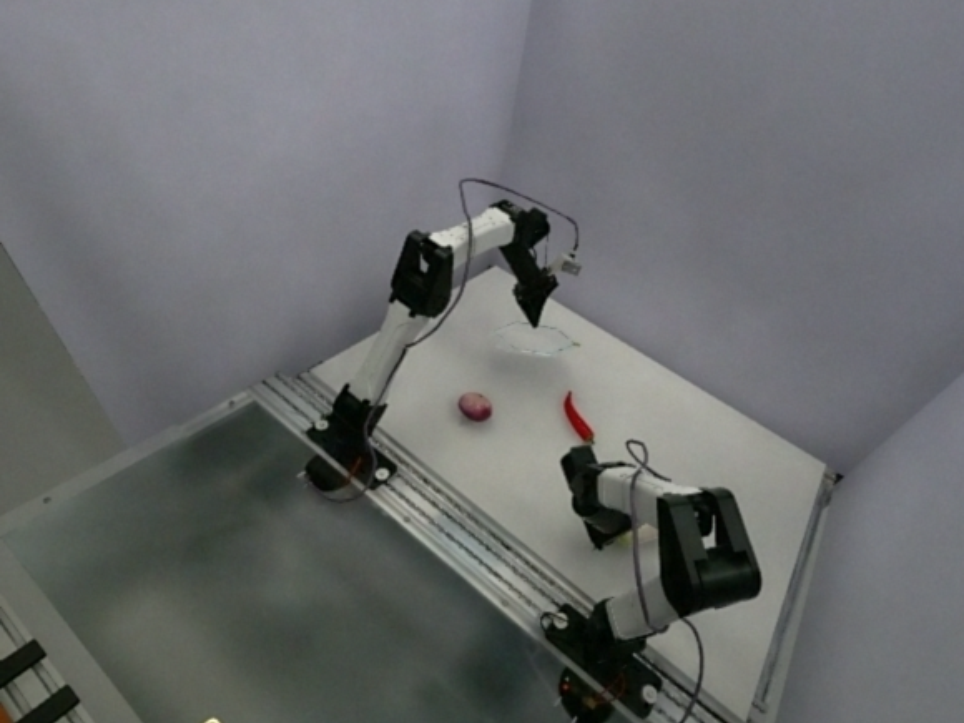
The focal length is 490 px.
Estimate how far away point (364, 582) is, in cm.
84.6
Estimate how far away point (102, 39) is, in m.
0.601
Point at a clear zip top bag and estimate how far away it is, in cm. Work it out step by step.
Pixel: (524, 336)
Edge pixels: (490, 332), (577, 347)
Size in the image = sqrt((577 - 490)**2 + (347 - 332)**2) = 88 px
Physical size ~ 22.5 cm
Depth = focal length * physical size / size in the image = 490 * 22.5 / 88 = 125.3 cm
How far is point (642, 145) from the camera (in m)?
1.169
